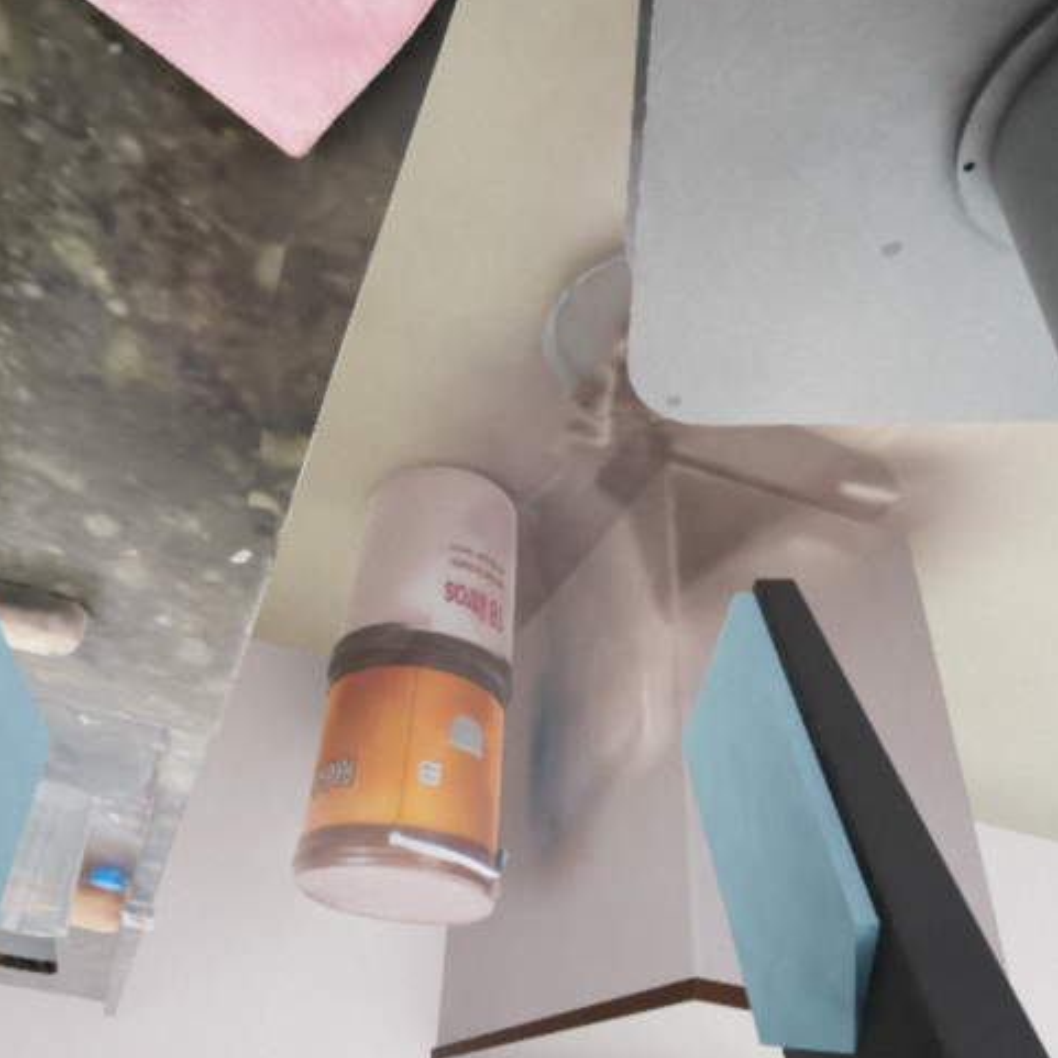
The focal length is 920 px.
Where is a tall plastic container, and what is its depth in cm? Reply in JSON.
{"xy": [432, 751], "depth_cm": 124.9}
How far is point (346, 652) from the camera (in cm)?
138.0
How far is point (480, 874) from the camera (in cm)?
119.9
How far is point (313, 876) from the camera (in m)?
1.24
